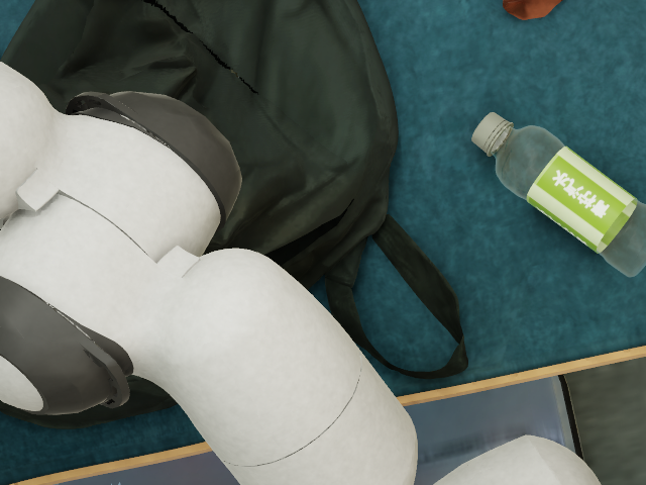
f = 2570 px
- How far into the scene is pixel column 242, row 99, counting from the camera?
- 2.08 meters
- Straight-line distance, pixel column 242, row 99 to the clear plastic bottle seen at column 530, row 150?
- 0.24 meters
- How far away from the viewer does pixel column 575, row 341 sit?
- 2.06 meters
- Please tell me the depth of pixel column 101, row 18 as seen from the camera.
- 2.10 meters
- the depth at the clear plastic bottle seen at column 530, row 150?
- 2.03 meters
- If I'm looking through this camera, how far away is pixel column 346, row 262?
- 2.09 meters
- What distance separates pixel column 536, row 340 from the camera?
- 2.06 meters
